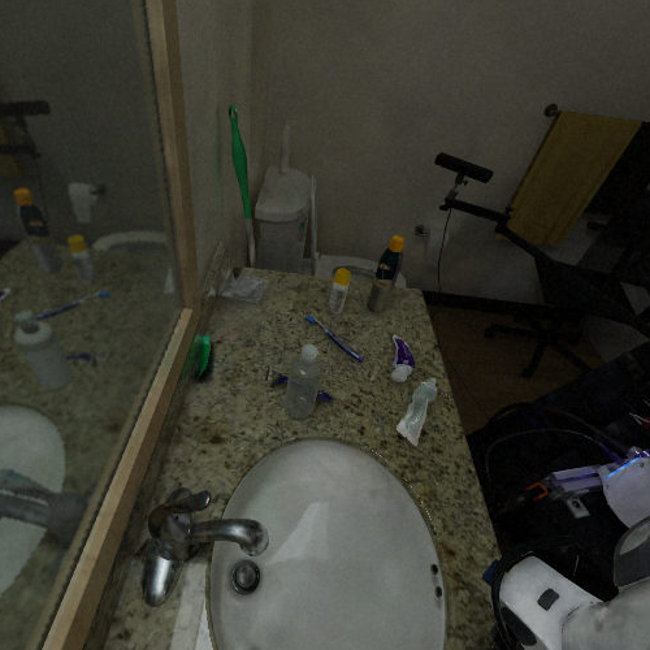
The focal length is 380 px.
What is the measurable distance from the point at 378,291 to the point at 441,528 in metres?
0.55

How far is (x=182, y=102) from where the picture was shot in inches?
20.60

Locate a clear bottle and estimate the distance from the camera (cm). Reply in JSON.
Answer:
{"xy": [308, 388], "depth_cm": 64.6}

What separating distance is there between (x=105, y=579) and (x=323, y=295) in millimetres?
771

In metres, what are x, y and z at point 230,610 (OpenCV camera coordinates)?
(-0.158, 0.473, 0.567)

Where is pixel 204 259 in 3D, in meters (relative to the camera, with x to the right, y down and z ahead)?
(-0.275, -0.142, 0.842)

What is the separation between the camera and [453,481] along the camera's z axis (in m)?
0.67

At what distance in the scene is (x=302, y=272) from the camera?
6.142 ft

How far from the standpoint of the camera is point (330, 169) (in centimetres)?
201.3

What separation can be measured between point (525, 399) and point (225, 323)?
1767 mm

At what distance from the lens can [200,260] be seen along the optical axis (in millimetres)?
805

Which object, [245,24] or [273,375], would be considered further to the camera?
[245,24]

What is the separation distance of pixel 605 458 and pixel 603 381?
36.2cm

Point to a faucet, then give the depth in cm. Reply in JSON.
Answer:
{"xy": [165, 523], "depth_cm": 42.6}

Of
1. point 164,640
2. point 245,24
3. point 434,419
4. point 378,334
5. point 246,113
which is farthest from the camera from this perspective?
point 246,113

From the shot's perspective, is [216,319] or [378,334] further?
[378,334]

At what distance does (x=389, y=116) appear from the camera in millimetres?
1876

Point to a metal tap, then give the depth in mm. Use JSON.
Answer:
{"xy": [170, 560], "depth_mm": 467}

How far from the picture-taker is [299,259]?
168.2 centimetres

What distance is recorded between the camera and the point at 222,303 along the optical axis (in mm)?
926
